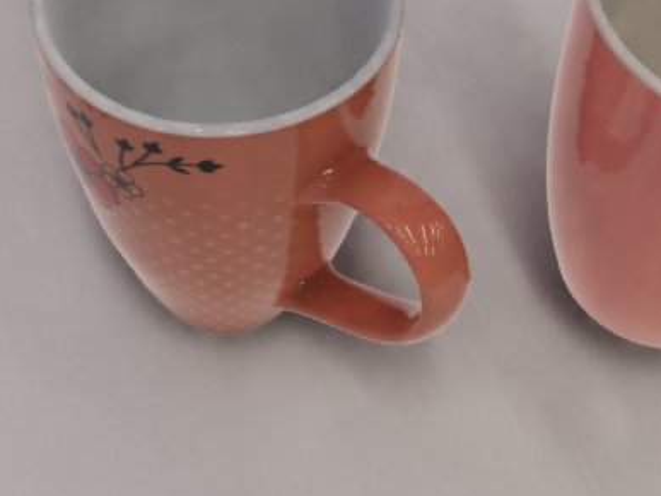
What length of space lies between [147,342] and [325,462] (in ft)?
0.193

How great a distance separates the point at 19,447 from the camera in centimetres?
35.7

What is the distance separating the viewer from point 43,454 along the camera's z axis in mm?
356

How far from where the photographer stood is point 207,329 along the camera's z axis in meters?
0.372

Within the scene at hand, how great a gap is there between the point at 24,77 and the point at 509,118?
0.148 metres

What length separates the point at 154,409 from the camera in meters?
0.364

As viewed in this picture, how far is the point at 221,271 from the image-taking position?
333mm

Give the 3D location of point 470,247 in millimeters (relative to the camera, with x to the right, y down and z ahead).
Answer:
(40, 0, 396)

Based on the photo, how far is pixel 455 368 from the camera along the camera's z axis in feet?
1.226

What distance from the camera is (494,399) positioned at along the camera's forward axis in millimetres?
369

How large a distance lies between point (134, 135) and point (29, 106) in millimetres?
141

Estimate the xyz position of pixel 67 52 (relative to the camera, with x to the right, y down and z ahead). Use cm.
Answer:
(-6.2, -4.6, 33.0)

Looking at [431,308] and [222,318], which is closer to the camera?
[431,308]

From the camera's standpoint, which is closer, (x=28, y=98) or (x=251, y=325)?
(x=251, y=325)

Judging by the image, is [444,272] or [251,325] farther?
[251,325]

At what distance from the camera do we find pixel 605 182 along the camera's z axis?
30.4cm

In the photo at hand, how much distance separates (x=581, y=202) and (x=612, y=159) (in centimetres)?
2.3
